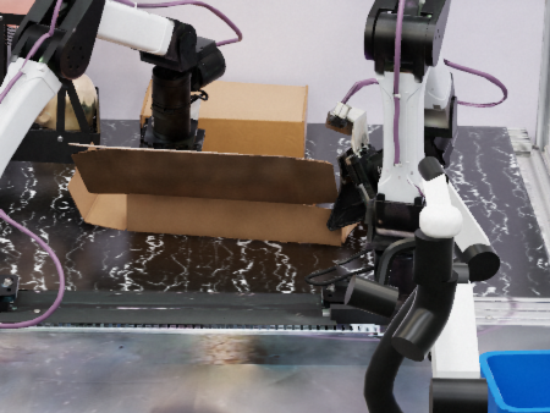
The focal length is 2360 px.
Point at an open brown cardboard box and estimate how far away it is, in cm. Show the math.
Pixel: (122, 177)
Endpoints: (68, 183), (334, 202)
Apparent size = √((334 - 68)² + (202 - 183)²) = 267 px
True size ≈ 40.1 cm
Depth = focal length × true size / apparent size = 2360 × 40.1 / 267 = 354.4 cm
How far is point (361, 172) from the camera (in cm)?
330.5
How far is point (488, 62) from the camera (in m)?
3.937
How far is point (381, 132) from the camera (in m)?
3.867
